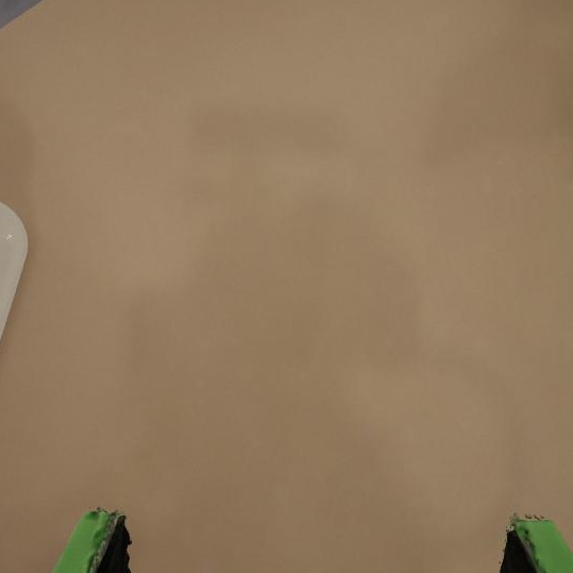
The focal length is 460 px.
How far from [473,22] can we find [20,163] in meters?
0.288

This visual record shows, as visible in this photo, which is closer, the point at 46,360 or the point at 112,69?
the point at 46,360

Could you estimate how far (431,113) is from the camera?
25.7 cm

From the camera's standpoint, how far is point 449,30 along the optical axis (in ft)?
0.863

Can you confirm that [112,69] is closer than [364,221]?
No

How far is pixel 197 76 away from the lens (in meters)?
0.283

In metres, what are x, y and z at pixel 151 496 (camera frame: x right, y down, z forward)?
(-0.071, 0.110, 0.250)

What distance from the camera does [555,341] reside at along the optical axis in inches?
9.06

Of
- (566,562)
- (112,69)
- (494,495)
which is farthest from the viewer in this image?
(112,69)

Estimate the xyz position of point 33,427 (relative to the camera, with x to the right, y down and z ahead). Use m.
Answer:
(-0.140, 0.078, 0.265)

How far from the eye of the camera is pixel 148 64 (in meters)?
0.290

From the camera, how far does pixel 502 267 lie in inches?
9.42

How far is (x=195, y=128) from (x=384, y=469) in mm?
219

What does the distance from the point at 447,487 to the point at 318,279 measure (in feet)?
0.401

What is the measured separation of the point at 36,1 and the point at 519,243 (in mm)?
1680

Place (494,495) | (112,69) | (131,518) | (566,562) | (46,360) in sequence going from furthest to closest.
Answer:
(112,69)
(46,360)
(131,518)
(494,495)
(566,562)

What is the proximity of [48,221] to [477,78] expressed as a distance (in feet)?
0.876

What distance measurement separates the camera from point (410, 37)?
266 millimetres

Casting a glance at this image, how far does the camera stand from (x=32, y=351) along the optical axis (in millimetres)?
272

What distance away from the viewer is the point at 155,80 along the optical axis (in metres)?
0.287

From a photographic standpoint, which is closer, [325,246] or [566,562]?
[566,562]

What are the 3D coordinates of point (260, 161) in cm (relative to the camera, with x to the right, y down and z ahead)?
(-1.5, -7.4, 26.9)

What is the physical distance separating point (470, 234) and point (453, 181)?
3.1cm
